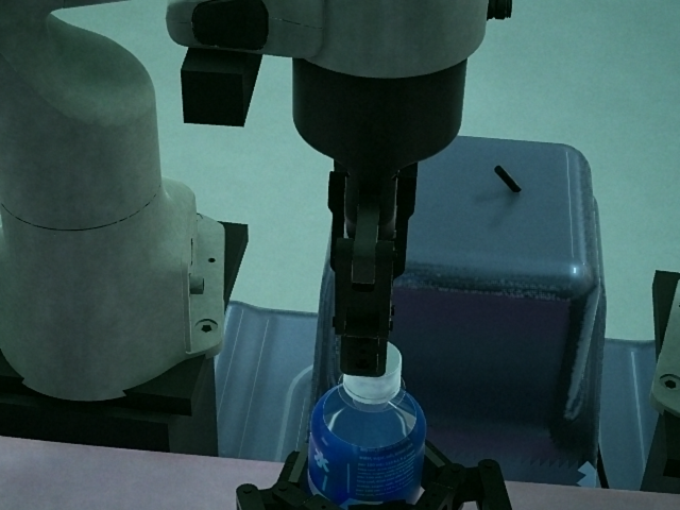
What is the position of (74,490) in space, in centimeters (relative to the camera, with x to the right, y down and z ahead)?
(-17.6, 15.7, 88.3)

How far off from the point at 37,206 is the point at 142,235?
76 mm

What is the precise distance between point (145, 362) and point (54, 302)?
0.081m

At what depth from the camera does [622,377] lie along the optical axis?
1490 millimetres

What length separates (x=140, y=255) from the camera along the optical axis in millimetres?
895

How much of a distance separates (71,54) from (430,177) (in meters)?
0.390

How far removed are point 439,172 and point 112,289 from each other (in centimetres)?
34.4

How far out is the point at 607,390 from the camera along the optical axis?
4.833ft

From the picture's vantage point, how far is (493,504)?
2.295 ft

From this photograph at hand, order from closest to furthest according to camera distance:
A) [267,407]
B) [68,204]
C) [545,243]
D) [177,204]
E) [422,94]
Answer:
1. [422,94]
2. [68,204]
3. [177,204]
4. [545,243]
5. [267,407]

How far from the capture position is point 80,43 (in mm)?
832

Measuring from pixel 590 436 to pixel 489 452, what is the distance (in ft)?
0.285

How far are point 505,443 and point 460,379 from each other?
79mm

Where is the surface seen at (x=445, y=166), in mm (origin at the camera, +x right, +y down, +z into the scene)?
(90, -76, 1132)

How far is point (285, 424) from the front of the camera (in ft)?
4.657

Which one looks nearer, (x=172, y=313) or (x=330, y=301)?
(x=172, y=313)

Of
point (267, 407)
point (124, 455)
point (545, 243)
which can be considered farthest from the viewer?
point (267, 407)

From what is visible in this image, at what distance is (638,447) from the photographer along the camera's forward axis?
4.612ft

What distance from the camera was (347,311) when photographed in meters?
0.591

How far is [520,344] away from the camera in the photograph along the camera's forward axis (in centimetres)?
106.4

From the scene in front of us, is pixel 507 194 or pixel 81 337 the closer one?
pixel 81 337

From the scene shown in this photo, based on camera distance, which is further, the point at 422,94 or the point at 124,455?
the point at 124,455

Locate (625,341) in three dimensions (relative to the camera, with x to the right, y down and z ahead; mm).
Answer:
(332, 101, 1542)
